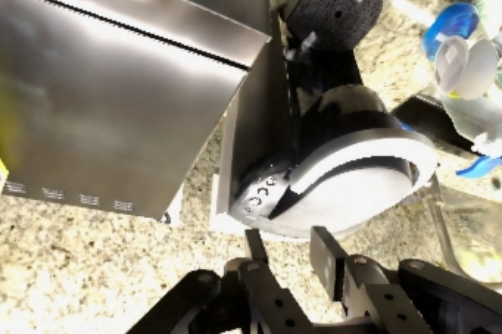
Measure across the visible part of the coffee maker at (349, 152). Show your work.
Physical size ≈ 26.0 cm
Edges: (237, 107), (423, 182)
Size in pixels = √((423 - 237)² + (182 - 107)²) = 201 px
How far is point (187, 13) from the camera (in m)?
0.17
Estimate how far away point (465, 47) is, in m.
0.44
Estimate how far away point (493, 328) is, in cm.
9.5
